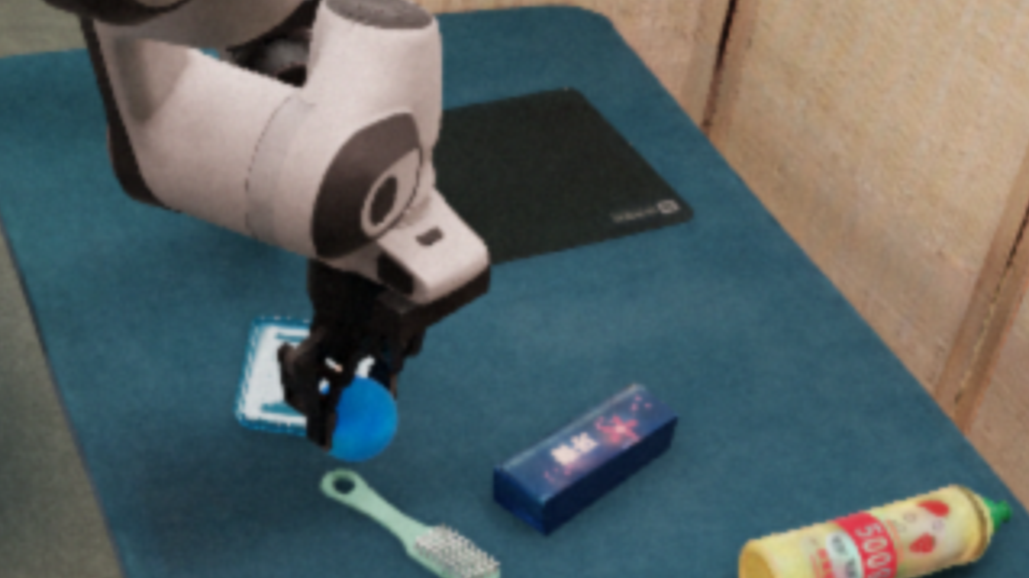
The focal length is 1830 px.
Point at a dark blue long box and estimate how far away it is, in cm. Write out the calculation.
Pixel: (633, 440)
Edge pixels: (563, 426), (609, 490)
Size in the image = sqrt((609 - 563)^2 + (490 - 426)^2) = 79 px
Physical size ≈ 6.1 cm
Depth = focal length * physical size / size in the image = 1830 * 6.1 / 79 = 141.3 cm
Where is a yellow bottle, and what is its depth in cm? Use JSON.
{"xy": [769, 563], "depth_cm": 132.4}
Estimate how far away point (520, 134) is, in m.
1.816
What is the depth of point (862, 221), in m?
2.059
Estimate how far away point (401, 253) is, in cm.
118.9
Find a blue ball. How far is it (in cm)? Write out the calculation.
Pixel: (372, 418)
Edge pixels: (359, 461), (371, 381)
Size in the image = sqrt((371 - 359)^2 + (461 - 381)^2) = 81 px
Physical size ≈ 5.9 cm
Depth = focal length * physical size / size in the image = 1830 * 5.9 / 81 = 133.3 cm
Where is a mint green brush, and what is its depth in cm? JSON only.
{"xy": [472, 573], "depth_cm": 134.9}
